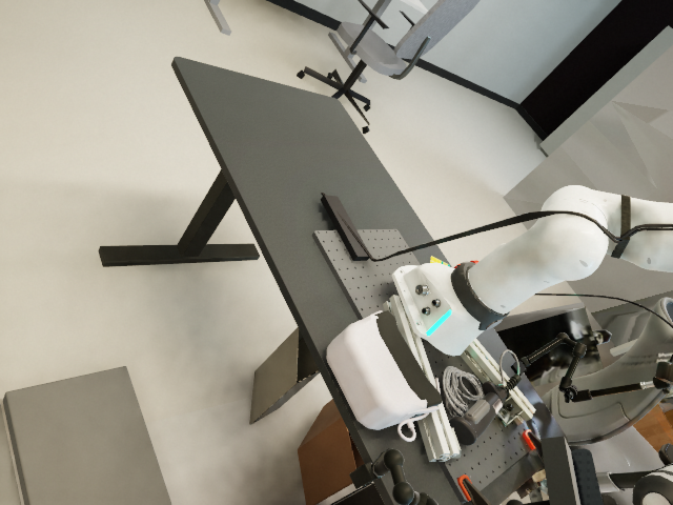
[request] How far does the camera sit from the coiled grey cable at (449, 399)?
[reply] 94 centimeters
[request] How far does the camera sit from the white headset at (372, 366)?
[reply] 80 centimeters
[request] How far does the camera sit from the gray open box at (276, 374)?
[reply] 149 centimeters
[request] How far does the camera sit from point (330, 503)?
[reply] 151 centimeters
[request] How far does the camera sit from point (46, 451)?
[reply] 113 centimeters
